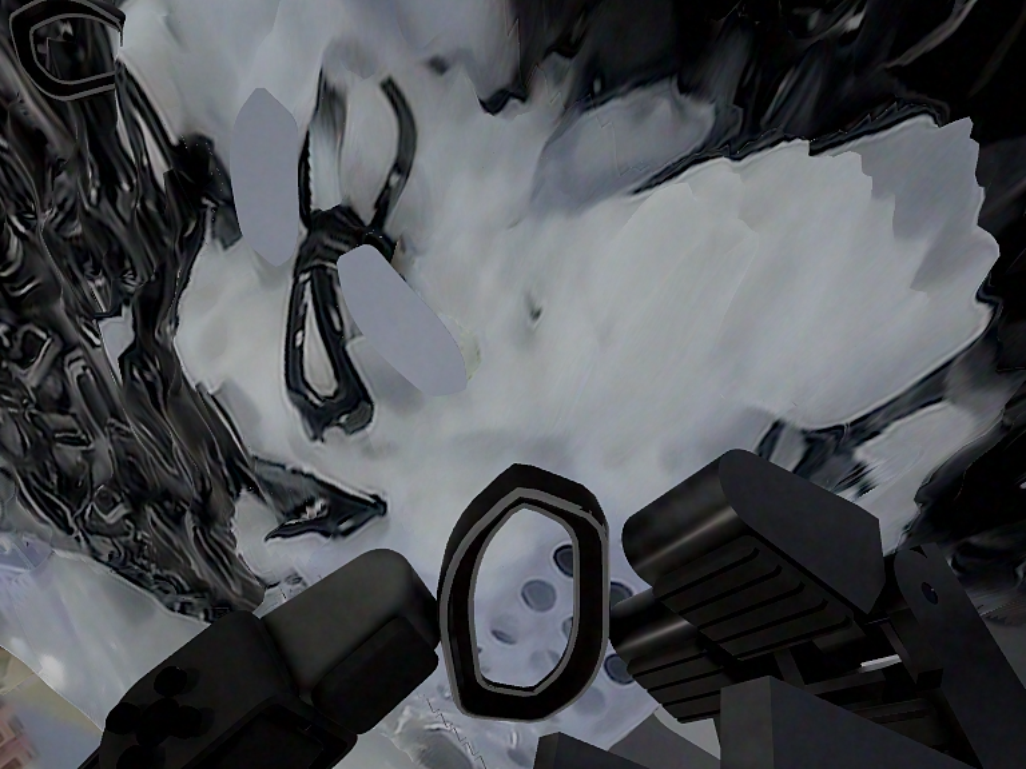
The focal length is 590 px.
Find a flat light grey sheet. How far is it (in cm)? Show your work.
Position in the image: (385, 298)
Opposite edges: (339, 258), (459, 391)
Size in the image = √((459 − 339)² + (391 − 258)²) = 179 px
Physical size ≈ 5.6 cm
Distance = focal length × physical size / size in the image = 590 × 5.6 / 179 = 18.5 cm
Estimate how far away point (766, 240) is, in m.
0.12
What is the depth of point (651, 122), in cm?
13.4
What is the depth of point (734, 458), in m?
0.08
